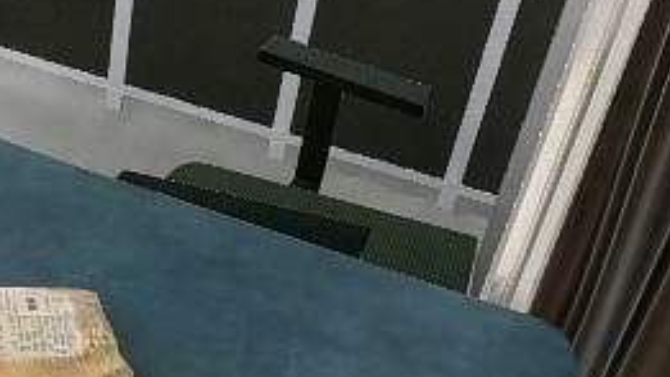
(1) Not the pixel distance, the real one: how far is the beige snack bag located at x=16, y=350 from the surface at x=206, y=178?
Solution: roughly 0.99 m
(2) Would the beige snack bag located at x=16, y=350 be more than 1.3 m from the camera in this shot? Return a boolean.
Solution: false
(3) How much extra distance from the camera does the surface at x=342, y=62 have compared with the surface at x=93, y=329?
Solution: roughly 0.99 m
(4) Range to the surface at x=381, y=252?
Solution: roughly 1.45 m
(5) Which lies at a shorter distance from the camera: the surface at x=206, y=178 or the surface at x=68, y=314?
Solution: the surface at x=68, y=314
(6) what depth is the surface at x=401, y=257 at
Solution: roughly 1.45 m
